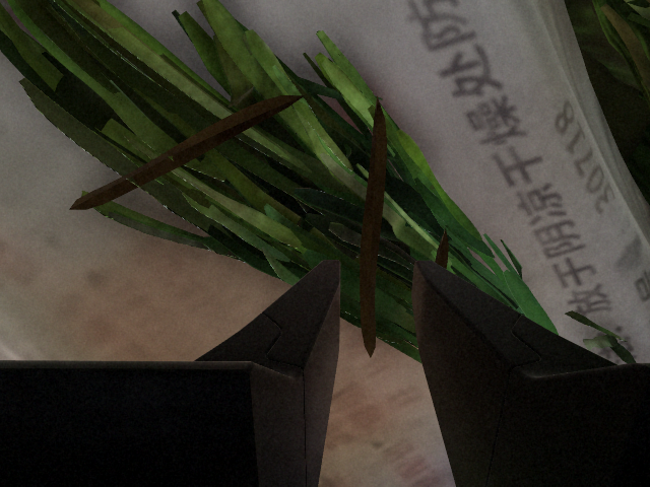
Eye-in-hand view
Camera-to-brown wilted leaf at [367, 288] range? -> 5.4 inches
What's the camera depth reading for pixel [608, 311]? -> 6.6 inches
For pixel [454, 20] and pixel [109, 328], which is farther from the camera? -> pixel [109, 328]
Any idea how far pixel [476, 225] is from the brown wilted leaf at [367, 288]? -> 1.8 inches
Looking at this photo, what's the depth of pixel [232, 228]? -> 5.2 inches
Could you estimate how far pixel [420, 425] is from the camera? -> 7.8 inches
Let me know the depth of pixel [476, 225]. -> 6.1 inches
